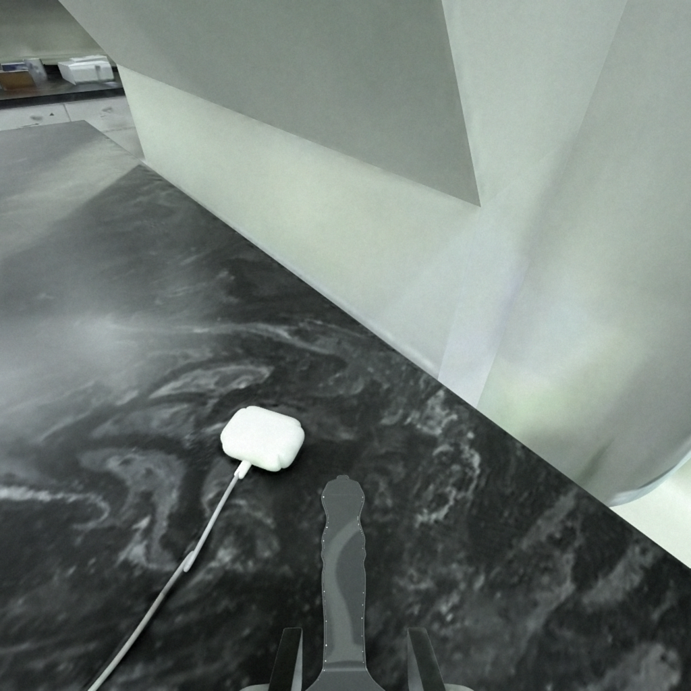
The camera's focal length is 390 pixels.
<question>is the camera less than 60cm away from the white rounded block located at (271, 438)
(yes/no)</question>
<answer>yes</answer>
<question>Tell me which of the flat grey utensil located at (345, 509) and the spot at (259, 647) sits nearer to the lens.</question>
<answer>the spot at (259, 647)</answer>
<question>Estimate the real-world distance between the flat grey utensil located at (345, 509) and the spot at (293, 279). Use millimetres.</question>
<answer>303mm</answer>
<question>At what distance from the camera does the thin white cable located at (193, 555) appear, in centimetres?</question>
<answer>23.8cm</answer>
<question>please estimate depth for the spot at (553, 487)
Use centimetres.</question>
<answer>27.8cm</answer>
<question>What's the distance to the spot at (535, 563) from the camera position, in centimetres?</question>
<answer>24.1cm</answer>
